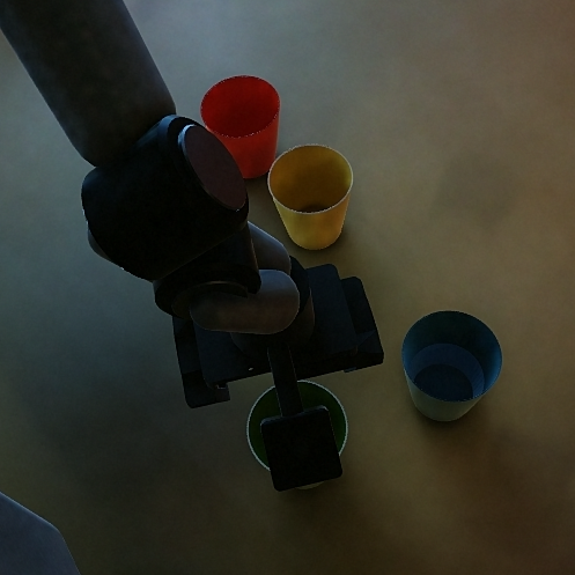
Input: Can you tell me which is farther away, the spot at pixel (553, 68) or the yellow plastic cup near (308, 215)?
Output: The spot at pixel (553, 68) sits farther back.
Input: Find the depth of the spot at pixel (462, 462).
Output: Maybe 683 millimetres.
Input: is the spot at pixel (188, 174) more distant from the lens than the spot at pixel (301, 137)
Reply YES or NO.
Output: NO
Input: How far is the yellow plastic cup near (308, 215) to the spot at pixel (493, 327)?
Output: Roughly 199 millimetres in a straight line.
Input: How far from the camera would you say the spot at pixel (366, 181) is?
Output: About 825 millimetres from the camera.
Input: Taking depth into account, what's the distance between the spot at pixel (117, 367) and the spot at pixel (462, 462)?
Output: 322 millimetres
